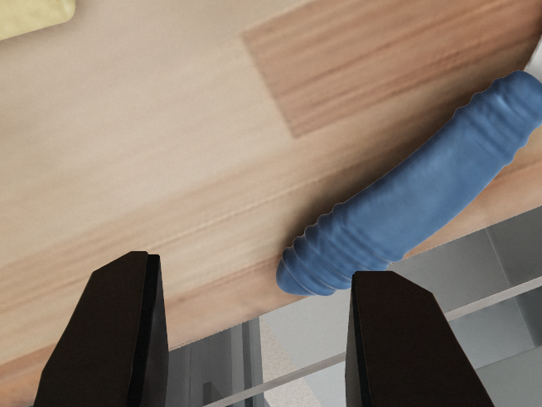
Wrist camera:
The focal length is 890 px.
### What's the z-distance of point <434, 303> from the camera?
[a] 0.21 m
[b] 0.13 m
b

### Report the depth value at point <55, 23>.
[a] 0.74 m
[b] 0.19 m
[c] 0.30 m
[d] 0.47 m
b

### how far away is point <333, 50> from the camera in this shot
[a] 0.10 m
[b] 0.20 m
b

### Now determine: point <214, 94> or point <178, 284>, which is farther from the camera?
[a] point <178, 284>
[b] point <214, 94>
a

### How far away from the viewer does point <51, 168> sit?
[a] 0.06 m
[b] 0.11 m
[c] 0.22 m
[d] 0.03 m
c

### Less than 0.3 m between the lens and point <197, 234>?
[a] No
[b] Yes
b

